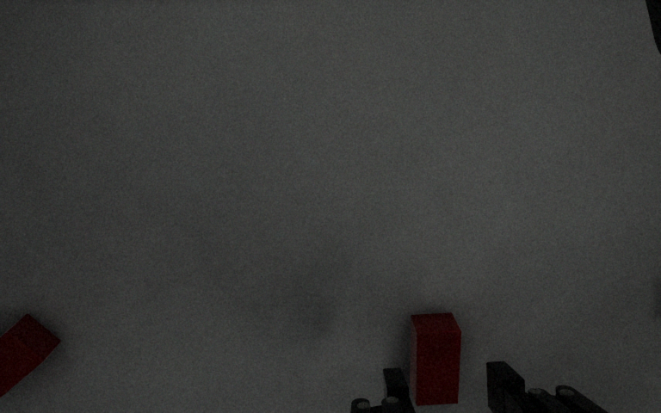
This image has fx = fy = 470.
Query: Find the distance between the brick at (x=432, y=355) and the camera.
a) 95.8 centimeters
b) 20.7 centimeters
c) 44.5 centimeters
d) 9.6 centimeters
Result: b
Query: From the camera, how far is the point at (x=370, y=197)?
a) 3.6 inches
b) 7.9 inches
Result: b
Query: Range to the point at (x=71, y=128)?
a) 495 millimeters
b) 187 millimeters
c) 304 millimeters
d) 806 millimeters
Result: b
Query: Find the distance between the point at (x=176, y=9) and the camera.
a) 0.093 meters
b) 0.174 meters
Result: b
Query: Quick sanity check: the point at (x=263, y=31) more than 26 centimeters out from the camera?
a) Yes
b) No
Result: b
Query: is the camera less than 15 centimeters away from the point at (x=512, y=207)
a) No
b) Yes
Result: a
